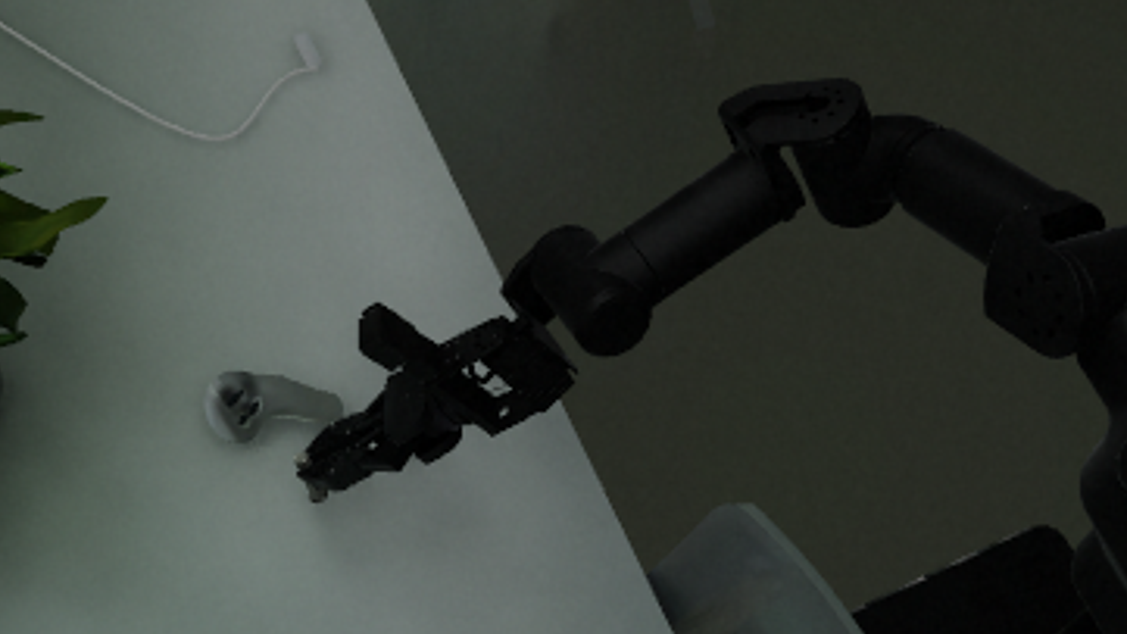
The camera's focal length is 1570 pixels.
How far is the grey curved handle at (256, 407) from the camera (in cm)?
150.3
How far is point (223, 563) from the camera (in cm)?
153.1
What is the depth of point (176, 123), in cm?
172.9
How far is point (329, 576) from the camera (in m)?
1.55
